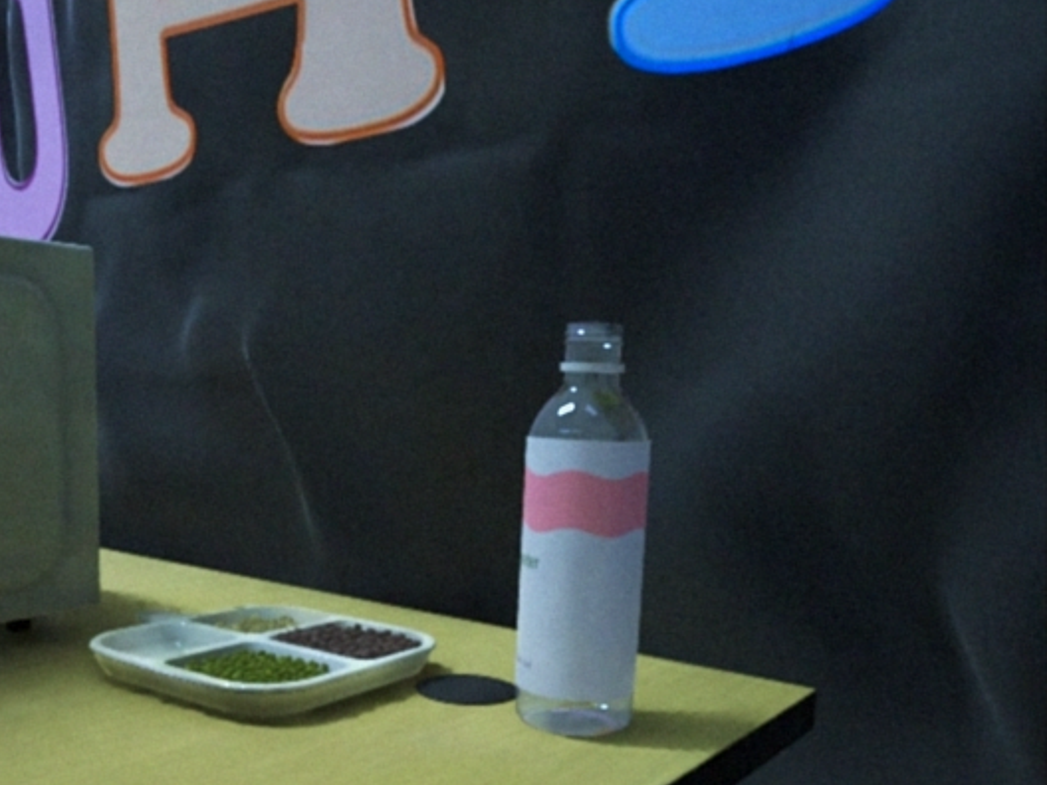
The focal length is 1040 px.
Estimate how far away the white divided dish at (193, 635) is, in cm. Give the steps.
Real size ≈ 18.7 cm
Opposite edges: (97, 660), (427, 660)
Size in the image = 427 - 97 = 330 px
Distance from the camera = focal length * real size / size in the image = 1040 * 18.7 / 330 = 58.9 cm
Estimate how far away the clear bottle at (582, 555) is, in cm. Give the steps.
Real size ≈ 20.3 cm
Opposite edges: (574, 735), (594, 323)
Size in the image = sqrt((594 - 574)^2 + (735 - 323)^2) = 412 px
Distance from the camera = focal length * real size / size in the image = 1040 * 20.3 / 412 = 51.2 cm
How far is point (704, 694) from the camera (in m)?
0.606
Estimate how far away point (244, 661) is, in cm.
58.2
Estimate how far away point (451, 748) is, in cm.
49.9
